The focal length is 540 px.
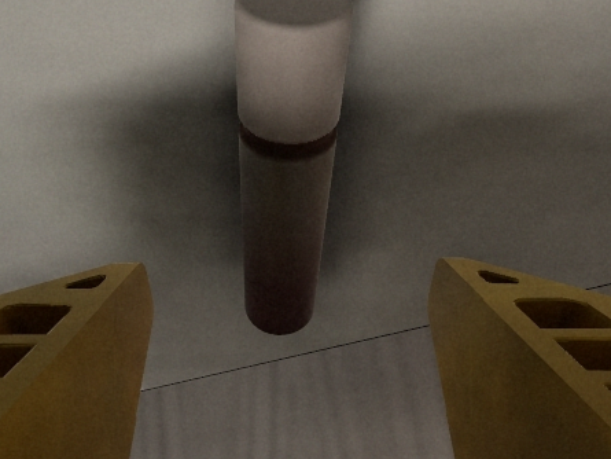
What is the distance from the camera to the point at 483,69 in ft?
0.36

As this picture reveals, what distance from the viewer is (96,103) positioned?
0.374 ft

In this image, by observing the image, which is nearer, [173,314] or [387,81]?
[387,81]

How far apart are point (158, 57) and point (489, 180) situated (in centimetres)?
8.1

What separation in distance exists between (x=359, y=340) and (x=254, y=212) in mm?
89

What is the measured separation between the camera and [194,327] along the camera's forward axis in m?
0.18

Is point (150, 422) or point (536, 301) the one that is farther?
point (150, 422)

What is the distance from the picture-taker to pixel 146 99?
114mm

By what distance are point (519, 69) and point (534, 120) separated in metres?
0.01

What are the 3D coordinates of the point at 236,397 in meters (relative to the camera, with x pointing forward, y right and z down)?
(0.262, -0.033, 0.082)

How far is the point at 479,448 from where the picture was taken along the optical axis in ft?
0.28

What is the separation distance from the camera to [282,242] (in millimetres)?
118

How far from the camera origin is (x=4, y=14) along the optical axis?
0.10 metres

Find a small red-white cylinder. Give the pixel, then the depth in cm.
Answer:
[272, 32], 8.2 cm

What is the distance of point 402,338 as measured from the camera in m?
0.25

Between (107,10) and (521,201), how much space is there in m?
0.10

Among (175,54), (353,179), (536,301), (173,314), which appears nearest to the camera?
(536,301)

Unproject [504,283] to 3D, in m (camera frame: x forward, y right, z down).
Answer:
(0.090, 0.032, 0.009)
